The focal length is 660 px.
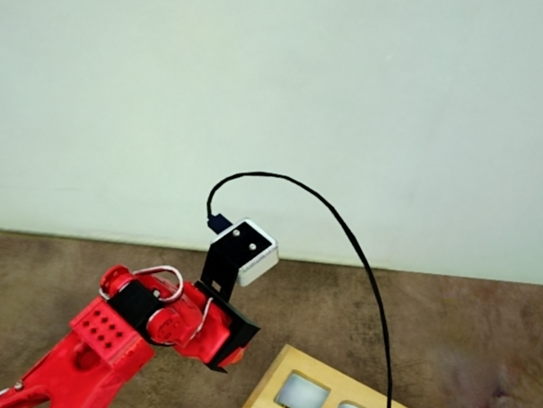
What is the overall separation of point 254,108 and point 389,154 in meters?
0.171

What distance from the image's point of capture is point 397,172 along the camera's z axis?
81.1 cm

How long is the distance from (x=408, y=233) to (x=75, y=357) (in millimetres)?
540

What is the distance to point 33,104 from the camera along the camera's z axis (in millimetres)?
791

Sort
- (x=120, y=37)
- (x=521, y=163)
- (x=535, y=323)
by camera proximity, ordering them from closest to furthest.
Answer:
(x=120, y=37), (x=521, y=163), (x=535, y=323)

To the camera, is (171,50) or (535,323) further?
(535,323)

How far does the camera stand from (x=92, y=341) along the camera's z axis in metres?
0.444

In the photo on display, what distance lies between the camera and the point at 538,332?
84.3cm

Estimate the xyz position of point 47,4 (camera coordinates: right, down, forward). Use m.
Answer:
(-0.235, -0.208, 0.694)

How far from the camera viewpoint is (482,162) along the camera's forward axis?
2.580 ft

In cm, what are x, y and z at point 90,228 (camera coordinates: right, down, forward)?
(-25.9, 3.5, 94.2)

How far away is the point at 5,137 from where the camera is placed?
833mm

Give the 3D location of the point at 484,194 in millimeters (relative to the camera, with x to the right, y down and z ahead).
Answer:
(264, -12, 822)

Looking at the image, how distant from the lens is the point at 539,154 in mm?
769

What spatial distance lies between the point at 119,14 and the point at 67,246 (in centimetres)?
35.9

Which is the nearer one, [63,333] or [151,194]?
[63,333]

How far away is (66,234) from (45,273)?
0.091 m

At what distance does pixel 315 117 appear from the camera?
0.763 metres

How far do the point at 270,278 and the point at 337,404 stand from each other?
29.8 centimetres

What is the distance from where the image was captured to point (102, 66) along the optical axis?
0.743 metres

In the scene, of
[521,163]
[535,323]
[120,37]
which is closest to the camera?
[120,37]

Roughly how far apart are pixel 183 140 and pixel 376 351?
13.81 inches

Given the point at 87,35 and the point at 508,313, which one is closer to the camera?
the point at 87,35
